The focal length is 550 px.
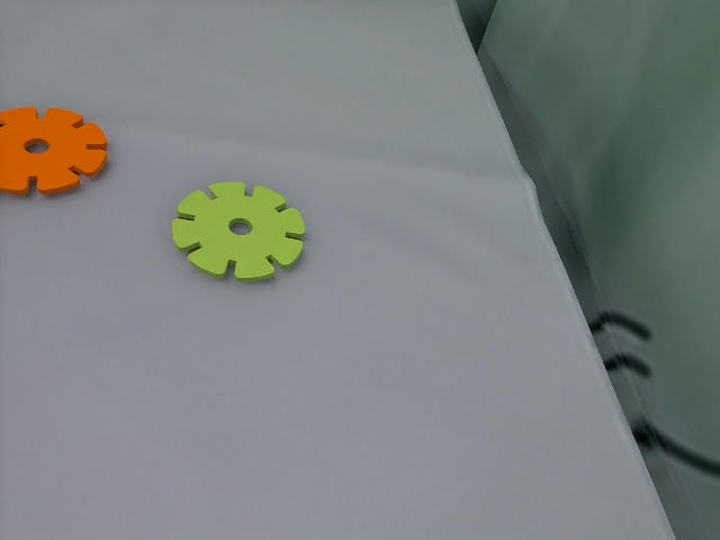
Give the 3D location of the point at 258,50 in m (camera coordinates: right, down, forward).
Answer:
(-0.036, -0.079, 0.196)

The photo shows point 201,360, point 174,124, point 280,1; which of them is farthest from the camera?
point 280,1

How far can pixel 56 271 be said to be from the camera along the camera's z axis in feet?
0.394

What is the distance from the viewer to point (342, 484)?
10.5 centimetres

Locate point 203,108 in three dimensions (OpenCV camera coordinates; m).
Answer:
(-0.048, -0.049, 0.167)

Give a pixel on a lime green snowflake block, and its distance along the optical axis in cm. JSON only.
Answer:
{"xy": [249, 269], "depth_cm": 12.9}

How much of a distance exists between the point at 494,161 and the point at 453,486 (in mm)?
112

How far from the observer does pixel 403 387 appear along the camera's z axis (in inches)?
4.78

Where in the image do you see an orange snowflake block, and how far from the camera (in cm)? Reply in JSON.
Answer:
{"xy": [59, 173], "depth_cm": 13.4}

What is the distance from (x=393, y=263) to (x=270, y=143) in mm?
54

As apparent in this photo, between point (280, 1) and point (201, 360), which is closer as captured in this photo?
point (201, 360)

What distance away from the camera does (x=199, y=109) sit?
167mm

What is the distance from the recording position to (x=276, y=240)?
137 mm

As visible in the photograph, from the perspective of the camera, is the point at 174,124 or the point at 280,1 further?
the point at 280,1

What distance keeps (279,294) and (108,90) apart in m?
0.087

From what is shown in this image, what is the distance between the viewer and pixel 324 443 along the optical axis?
10.9cm

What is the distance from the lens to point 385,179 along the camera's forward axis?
0.165 meters

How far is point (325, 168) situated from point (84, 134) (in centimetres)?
6.5

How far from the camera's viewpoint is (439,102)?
0.201 metres
